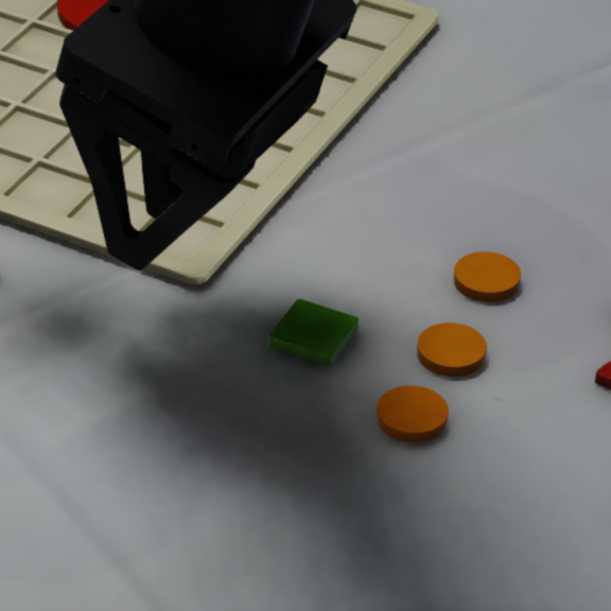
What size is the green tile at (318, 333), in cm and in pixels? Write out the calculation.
Actual span ≈ 2.7 cm
Endpoints: (280, 320), (347, 343)
Span in the image = √((347 - 280)² + (343 - 320)²) = 71 px
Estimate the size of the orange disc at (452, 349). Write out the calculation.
Actual span ≈ 2.6 cm
Endpoints: (416, 349), (486, 349)
Span in the image = 486 - 416 = 70 px
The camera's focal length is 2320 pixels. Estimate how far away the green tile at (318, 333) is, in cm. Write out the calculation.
Distance from the camera = focal length · actual span / span in the image = 2320 · 2.7 / 71 = 88.2 cm
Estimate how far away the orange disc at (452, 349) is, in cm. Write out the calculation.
Distance from the camera = focal length · actual span / span in the image = 2320 · 2.6 / 70 = 86.2 cm
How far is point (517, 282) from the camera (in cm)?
88.5
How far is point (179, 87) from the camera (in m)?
0.750
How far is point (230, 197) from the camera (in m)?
0.927
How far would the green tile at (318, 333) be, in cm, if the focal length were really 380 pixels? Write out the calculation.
Distance from the camera = focal length · actual span / span in the image = 380 · 2.7 / 71 = 14.5 cm
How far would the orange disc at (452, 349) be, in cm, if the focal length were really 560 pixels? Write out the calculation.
Distance from the camera = focal length · actual span / span in the image = 560 · 2.6 / 70 = 20.8 cm
